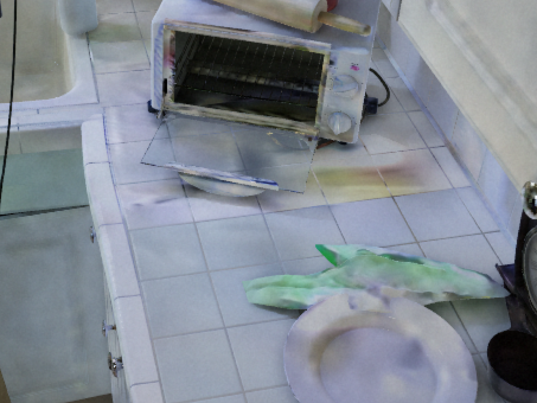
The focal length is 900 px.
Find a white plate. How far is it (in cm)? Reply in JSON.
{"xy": [372, 383], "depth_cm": 120.3}
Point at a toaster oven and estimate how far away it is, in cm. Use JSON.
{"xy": [237, 75], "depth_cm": 164.2}
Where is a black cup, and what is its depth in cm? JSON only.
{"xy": [528, 354], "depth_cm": 123.3}
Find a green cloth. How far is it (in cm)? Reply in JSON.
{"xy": [372, 273], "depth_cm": 131.8}
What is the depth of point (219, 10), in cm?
155.9
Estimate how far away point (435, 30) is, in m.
0.897
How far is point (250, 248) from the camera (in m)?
1.398
